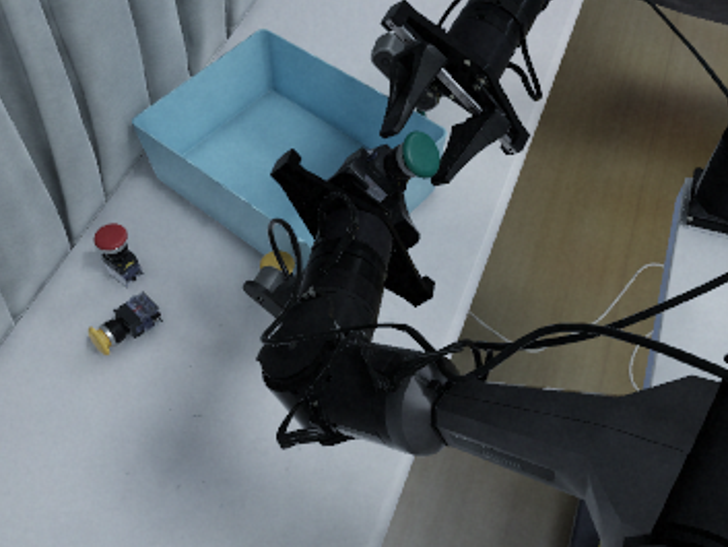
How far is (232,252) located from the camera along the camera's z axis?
0.962 meters

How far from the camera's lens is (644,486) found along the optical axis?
323mm

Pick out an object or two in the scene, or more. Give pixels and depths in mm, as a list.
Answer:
- yellow button [137,312]: 878 mm

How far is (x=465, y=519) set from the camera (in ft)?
4.958

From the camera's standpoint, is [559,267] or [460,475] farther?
[559,267]

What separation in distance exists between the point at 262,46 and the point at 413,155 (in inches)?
21.37

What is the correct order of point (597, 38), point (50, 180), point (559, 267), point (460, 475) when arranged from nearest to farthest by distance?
point (50, 180), point (460, 475), point (559, 267), point (597, 38)

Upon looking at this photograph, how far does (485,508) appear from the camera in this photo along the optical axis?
152.3 cm

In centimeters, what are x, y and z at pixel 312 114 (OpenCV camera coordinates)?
(-7.2, -21.9, 109.7)

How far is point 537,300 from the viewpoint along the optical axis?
1806mm

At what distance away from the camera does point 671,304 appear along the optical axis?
36.5 cm

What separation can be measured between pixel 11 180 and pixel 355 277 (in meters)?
0.427

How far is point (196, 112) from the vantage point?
1037 millimetres

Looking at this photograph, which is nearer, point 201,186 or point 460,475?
point 201,186

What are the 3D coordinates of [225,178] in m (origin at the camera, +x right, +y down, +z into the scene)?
(-0.181, -0.123, 1.029)

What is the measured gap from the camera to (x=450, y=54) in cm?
63.1

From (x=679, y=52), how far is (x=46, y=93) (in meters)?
1.999
